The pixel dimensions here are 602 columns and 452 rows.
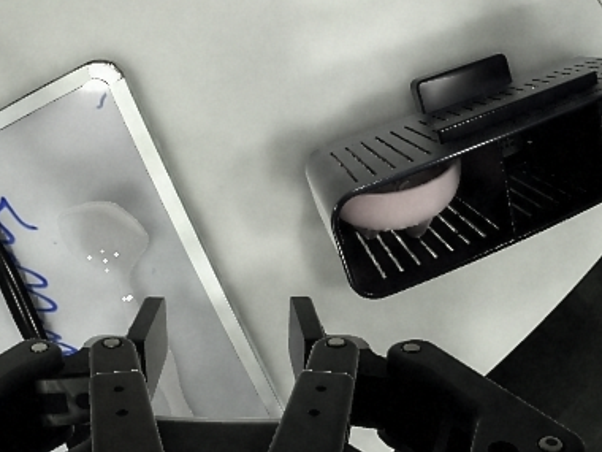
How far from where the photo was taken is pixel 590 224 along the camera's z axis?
39.9 cm

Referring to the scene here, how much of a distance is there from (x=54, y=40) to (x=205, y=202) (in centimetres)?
15.7

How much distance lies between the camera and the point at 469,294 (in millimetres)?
402

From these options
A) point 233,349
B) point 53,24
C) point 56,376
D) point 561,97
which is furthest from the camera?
point 233,349

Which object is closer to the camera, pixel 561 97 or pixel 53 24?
pixel 561 97

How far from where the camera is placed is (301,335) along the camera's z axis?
5.49 inches

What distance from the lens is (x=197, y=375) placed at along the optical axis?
380 mm

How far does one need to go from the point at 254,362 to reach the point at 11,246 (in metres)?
0.21

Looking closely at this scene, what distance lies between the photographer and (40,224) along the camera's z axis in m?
0.33

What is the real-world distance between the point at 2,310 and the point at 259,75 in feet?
0.88

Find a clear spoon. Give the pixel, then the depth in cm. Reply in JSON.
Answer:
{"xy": [111, 227], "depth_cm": 31.7}

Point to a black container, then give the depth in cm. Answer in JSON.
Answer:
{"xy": [563, 165], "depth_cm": 30.6}

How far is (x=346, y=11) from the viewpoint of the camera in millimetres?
319

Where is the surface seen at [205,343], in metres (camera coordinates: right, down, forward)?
(-0.072, 0.090, 0.372)

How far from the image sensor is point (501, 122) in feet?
0.86

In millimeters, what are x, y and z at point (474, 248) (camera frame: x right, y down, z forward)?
(97, 13, 270)

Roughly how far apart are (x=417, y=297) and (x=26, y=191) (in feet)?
1.01

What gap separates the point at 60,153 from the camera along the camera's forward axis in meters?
0.31

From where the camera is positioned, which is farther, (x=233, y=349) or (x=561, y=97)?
(x=233, y=349)
